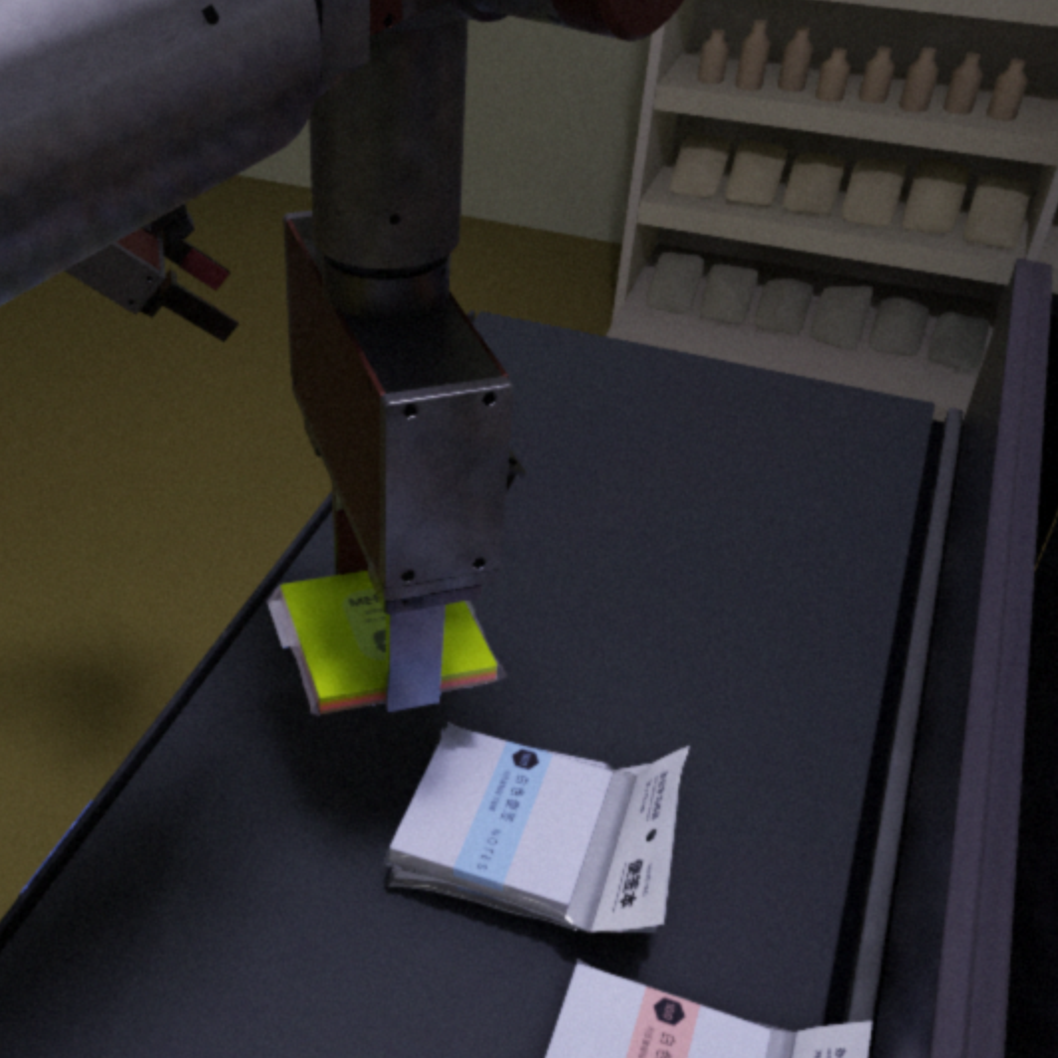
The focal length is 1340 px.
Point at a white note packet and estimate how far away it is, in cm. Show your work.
Location: (561, 834)
Edges: (409, 804), (667, 843)
Size in the image = √((667 − 409)² + (843 − 804)²) = 261 px
True size ≈ 10.9 cm
Distance = focal length × true size ÷ size in the image = 1340 × 10.9 ÷ 261 = 56.0 cm
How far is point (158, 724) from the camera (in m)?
0.668
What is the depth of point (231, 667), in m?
0.697
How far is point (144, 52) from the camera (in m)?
0.269
